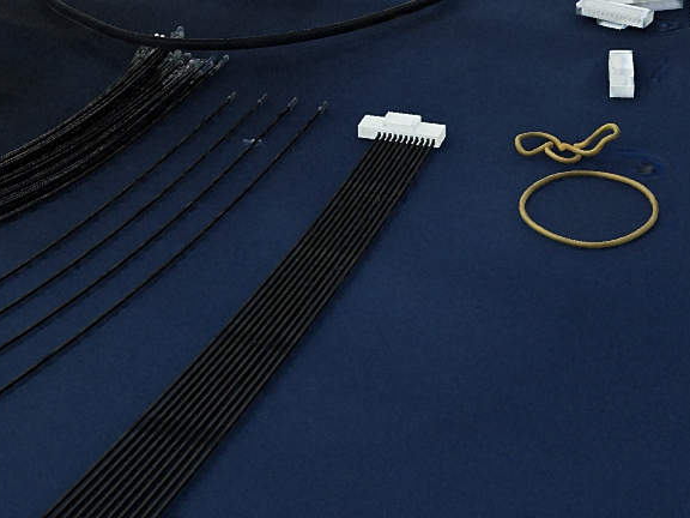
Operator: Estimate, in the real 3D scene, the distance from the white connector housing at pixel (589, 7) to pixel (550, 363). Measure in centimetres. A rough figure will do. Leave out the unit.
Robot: 21
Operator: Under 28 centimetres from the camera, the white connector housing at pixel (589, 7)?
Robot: no
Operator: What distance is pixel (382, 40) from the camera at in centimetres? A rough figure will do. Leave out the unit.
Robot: 52
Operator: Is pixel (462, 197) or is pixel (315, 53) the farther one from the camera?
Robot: pixel (315, 53)
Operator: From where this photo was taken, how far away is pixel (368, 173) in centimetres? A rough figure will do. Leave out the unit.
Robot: 43
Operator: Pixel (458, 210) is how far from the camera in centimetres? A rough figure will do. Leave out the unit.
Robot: 42
